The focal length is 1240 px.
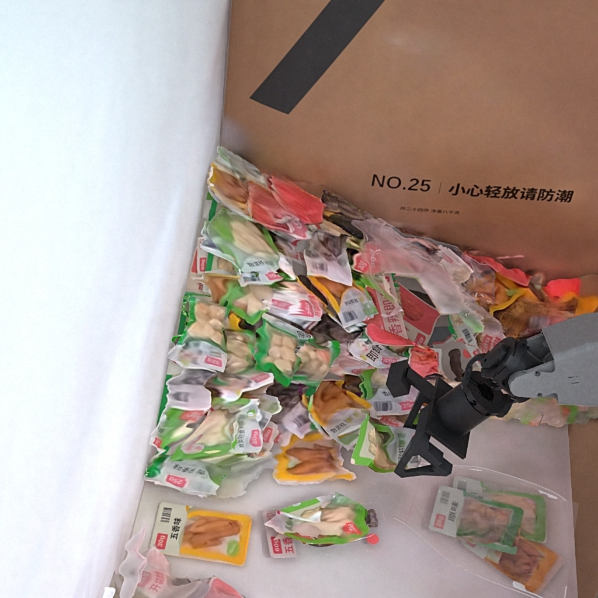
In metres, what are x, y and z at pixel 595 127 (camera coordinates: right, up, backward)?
(0.443, 0.257, -1.846)

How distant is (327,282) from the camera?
1.854 metres

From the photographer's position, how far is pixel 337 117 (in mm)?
1891

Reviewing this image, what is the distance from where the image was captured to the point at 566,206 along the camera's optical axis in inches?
76.90

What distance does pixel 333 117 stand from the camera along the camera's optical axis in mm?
1893

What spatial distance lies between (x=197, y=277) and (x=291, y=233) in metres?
0.160

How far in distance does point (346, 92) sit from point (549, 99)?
0.985 ft

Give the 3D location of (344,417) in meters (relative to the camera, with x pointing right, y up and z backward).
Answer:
(0.067, -0.172, -1.802)

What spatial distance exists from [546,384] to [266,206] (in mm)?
587

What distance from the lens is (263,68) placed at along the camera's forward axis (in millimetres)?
1892

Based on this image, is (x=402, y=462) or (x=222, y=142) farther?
(x=222, y=142)

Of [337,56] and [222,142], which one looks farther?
[222,142]

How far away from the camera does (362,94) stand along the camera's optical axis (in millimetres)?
1853

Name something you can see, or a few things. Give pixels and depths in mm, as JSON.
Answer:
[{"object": "clear plastic bag", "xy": [517, 544], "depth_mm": 1680}]

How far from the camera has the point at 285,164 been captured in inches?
78.23

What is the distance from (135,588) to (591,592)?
3.363 feet

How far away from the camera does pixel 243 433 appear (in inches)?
67.79
